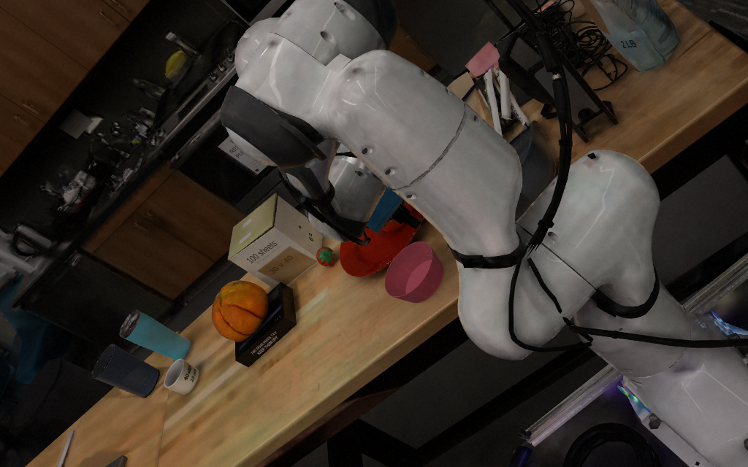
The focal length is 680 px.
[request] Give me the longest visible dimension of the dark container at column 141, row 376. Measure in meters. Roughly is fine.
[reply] 0.2
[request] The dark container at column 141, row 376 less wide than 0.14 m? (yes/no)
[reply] yes
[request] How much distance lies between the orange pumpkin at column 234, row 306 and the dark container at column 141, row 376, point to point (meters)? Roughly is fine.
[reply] 0.5
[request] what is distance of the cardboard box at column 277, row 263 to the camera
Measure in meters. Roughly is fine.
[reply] 1.6
